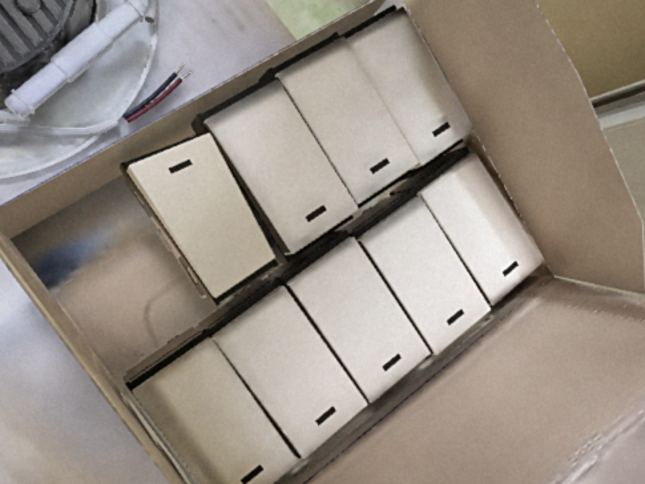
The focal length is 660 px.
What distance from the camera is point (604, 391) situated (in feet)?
0.467

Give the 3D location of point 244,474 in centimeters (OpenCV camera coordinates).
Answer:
(-1.9, 5.7, 16.2)

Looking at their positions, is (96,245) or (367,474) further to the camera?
(96,245)

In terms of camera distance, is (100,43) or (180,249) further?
(100,43)

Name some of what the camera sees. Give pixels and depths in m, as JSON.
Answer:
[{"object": "switch module", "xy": [341, 77], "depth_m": 0.176}]

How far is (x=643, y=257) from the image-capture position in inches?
6.13

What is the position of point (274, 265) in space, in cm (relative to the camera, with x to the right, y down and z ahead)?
(-1.2, 0.6, 17.2)

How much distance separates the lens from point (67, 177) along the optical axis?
0.157 m

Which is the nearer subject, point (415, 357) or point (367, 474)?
point (367, 474)

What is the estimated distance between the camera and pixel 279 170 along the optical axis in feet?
0.554

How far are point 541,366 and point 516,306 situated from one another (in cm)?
3.3

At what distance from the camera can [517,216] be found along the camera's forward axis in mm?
193

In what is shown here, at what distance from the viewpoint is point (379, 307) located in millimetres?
176

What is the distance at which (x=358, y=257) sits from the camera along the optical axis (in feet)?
0.576

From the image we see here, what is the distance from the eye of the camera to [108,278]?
18.8 centimetres

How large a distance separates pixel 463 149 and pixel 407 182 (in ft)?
0.062

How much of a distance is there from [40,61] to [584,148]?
6.08 inches

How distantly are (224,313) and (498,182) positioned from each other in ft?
0.286
